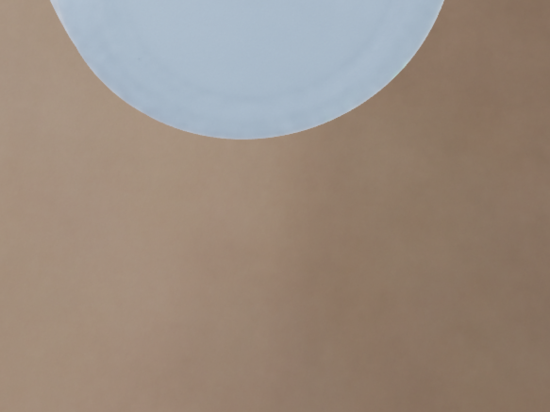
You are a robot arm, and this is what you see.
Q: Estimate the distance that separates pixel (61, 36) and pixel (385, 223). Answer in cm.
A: 14.1 cm
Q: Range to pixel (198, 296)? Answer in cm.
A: 47.7 cm
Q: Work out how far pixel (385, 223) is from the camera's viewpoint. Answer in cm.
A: 48.9 cm
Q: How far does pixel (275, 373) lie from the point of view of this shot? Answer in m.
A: 0.474 m
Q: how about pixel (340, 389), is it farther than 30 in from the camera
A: Nope
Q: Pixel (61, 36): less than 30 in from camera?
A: Yep
